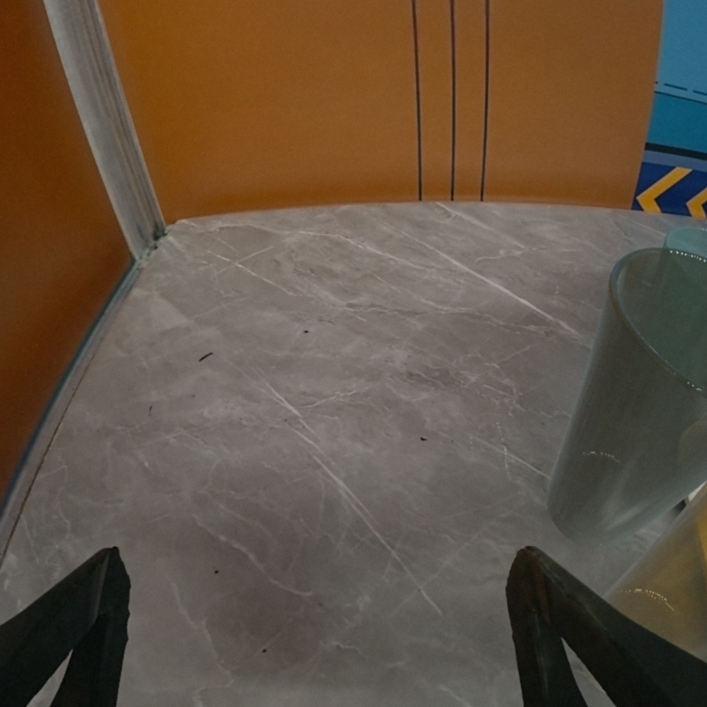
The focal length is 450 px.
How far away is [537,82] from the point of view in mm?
390

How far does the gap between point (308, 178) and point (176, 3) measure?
0.819 ft

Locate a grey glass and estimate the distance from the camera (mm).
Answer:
[637,412], 130 mm

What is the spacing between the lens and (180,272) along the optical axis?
41.5 cm

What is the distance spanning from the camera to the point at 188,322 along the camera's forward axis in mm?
360

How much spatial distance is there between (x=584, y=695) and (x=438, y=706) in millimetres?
73

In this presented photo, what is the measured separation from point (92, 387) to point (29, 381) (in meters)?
0.08

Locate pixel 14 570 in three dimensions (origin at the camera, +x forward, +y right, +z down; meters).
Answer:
(0.211, -0.217, 0.143)

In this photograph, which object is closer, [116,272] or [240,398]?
[240,398]

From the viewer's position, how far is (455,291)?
36.0 centimetres

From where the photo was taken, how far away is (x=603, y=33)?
338mm

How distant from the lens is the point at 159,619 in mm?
196

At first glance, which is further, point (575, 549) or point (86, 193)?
point (86, 193)

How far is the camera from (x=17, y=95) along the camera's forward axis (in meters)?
0.27

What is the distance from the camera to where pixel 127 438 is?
28.2 cm

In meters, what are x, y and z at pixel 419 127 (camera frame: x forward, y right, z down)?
(0.440, 0.073, -0.241)

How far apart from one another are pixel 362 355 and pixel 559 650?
0.824 ft

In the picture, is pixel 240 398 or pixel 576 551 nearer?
pixel 576 551
